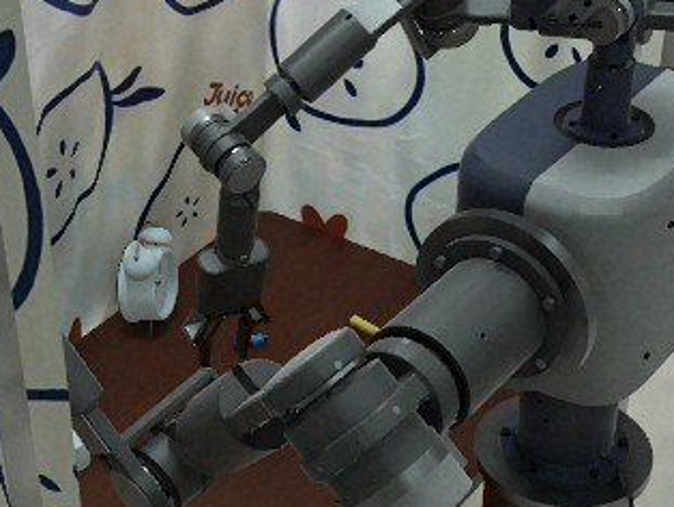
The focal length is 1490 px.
Prompt: camera to the surface at (95, 338) distance pls
Use m. Just the number.
Response: 2.10

Prompt: I want the one farther from the camera, the surface at (591, 228) or the surface at (147, 26).
Response: surface at (147, 26)

Prompt: how far away is the white twin bell alarm clock located at (147, 276) from the camera in this shot
Use m. Just the number.
Response: 2.04

